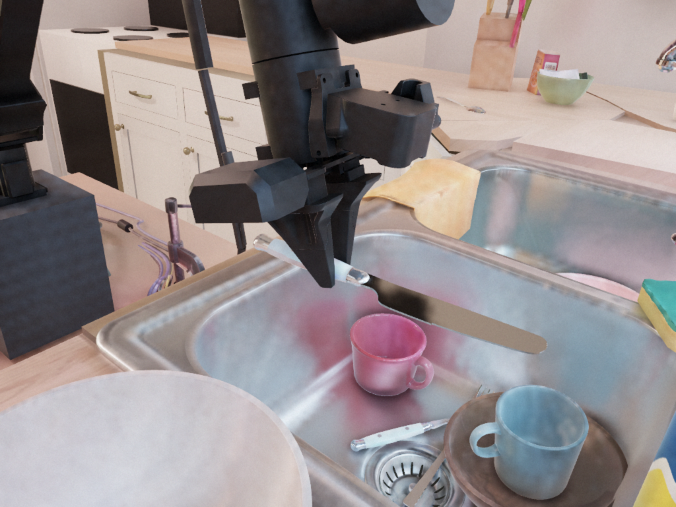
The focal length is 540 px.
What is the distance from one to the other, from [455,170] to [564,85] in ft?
2.12

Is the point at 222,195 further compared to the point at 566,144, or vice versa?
the point at 566,144

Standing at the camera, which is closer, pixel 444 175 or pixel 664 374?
pixel 664 374

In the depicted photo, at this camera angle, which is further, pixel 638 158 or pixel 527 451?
pixel 638 158

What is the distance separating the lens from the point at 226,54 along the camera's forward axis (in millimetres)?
2015

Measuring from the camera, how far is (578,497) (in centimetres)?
57.5

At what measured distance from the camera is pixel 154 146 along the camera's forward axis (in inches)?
83.01

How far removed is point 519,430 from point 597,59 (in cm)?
164.1

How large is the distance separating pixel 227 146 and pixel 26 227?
1238 millimetres

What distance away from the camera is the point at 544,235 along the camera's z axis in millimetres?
1003

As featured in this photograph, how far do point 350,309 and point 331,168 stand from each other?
382mm

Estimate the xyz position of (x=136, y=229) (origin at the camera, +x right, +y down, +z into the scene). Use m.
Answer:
(-0.372, -0.045, 0.995)

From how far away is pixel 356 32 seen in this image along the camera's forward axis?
0.980ft

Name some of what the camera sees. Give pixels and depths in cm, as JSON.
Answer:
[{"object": "wooden knife block", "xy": [494, 73], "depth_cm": 155.3}, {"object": "grey blue mug", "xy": [530, 451], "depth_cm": 53.4}, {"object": "green bowl", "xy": [549, 90], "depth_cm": 139.1}, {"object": "white handled fork", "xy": [392, 433], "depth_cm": 64.1}, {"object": "steel utensil", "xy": [430, 473], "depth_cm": 62.1}, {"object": "orange towel", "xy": [443, 204], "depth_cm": 86.2}]

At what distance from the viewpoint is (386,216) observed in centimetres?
76.0

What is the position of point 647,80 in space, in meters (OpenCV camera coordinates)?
(1.017, -0.570, 1.770)

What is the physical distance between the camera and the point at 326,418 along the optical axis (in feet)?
2.20

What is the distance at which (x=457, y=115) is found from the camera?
125.2 cm
